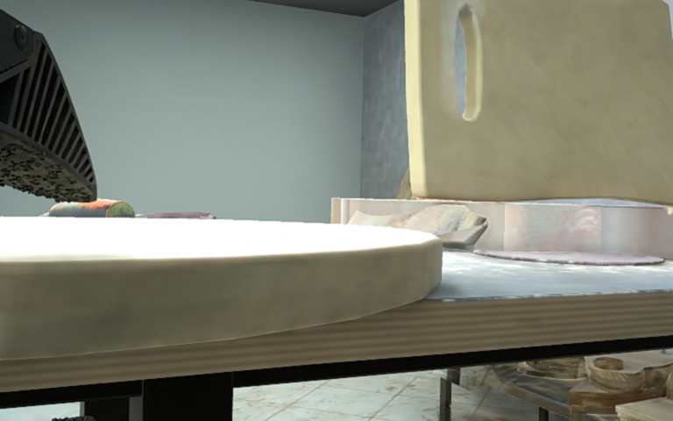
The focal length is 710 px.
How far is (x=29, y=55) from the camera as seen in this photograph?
148mm

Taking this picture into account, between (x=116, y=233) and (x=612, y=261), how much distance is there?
0.32m

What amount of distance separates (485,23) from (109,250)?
0.49 meters

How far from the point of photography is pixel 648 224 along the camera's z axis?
1.699ft

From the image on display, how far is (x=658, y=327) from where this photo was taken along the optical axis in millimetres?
331

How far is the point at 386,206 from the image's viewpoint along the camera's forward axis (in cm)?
60.2

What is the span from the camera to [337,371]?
433 millimetres

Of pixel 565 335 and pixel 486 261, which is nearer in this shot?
pixel 565 335

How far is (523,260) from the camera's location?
47.2cm

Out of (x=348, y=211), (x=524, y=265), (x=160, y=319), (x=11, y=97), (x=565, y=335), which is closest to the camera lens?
(x=11, y=97)

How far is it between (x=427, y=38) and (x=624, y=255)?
232mm

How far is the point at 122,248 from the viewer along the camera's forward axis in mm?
202

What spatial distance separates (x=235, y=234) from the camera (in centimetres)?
28.8

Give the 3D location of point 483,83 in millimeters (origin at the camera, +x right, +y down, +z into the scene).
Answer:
(127, -109, 615)

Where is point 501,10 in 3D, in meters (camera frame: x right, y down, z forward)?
(0.144, -0.175, 0.622)

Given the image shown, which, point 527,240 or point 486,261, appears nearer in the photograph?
point 486,261

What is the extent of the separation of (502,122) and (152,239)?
44.4 centimetres
